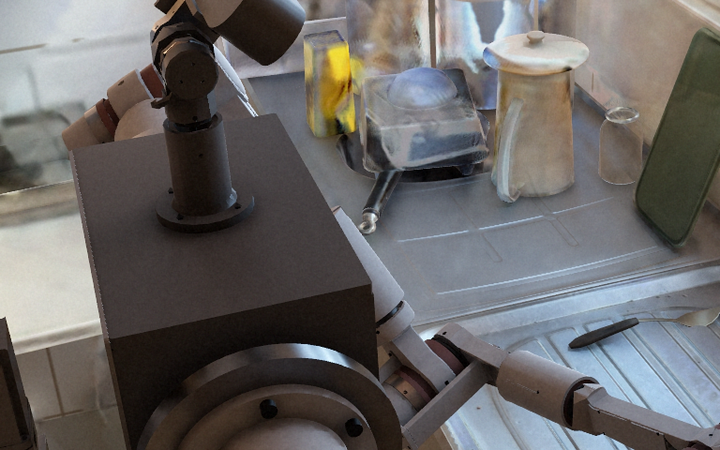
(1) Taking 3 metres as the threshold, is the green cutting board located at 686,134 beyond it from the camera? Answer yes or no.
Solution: No
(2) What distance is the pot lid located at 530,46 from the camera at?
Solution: Approximately 1.80 metres
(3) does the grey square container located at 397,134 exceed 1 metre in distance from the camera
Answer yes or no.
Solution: Yes
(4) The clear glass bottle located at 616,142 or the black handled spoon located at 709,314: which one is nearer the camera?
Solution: The black handled spoon
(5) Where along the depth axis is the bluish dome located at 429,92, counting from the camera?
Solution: Approximately 1.93 metres
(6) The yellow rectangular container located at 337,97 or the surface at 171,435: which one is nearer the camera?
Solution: The surface at 171,435
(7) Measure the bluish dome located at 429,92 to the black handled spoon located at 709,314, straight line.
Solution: Approximately 0.61 metres
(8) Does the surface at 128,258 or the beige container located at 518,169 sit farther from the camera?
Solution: The beige container located at 518,169
